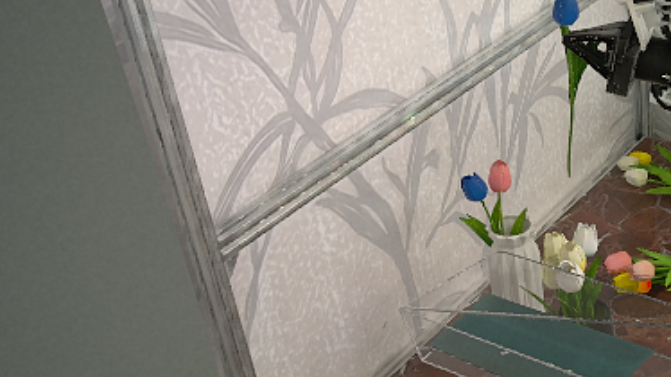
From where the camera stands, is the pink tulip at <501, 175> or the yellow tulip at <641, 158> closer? The pink tulip.
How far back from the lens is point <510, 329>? About 1.09 meters.
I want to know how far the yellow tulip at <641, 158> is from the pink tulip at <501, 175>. About 0.70 meters.
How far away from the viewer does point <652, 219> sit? About 1.87 meters.
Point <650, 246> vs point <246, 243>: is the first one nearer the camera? No.
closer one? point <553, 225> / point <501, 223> Point <501, 223>.
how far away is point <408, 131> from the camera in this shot About 1.53 meters.
